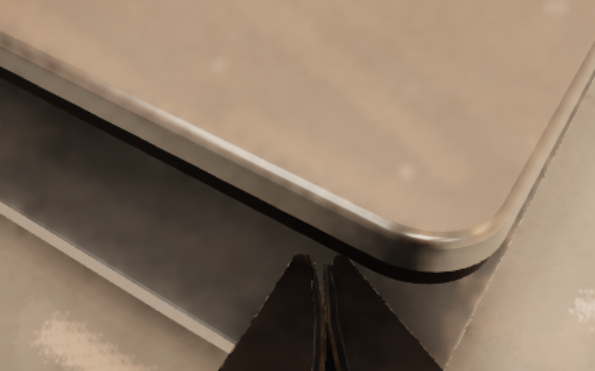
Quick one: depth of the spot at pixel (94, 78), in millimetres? about 70mm
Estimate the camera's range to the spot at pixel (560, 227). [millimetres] about 125mm
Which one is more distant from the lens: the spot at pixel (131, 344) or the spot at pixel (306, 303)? the spot at pixel (131, 344)
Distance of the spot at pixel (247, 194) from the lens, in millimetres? about 65mm
